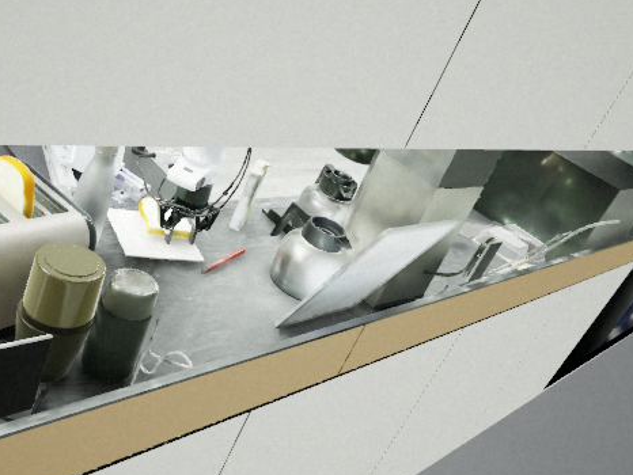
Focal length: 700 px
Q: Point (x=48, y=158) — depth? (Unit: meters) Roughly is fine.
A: 1.9 metres
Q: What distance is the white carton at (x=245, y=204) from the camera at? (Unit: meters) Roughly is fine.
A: 1.7 metres
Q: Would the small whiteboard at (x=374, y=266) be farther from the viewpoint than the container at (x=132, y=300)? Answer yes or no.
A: yes
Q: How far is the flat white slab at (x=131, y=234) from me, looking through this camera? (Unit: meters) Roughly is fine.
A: 1.5 metres
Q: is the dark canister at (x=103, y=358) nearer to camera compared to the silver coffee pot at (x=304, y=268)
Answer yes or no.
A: yes
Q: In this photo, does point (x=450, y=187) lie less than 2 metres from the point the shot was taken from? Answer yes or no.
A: yes
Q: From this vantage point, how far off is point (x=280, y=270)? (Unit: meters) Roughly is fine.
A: 1.6 metres
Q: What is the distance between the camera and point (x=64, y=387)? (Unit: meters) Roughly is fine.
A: 1.1 metres
